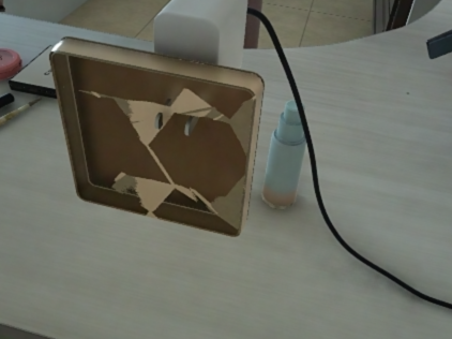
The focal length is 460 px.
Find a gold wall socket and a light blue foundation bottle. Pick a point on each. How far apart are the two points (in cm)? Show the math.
Gold wall socket: at (142, 182), depth ≈ 21.6 cm
Light blue foundation bottle: at (291, 141), depth ≈ 41.1 cm
Gap in the image plane ≈ 9.1 cm
Depth gap = 41.1 - 21.6 = 19.5 cm
Total distance = √(gap in the image plane² + depth gap²) = √(9.1² + 19.5²) = 21.5 cm
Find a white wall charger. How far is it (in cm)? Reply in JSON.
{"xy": [195, 15], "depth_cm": 17.5}
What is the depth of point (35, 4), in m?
2.144
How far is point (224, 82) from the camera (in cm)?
17.3
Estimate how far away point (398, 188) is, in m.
0.497
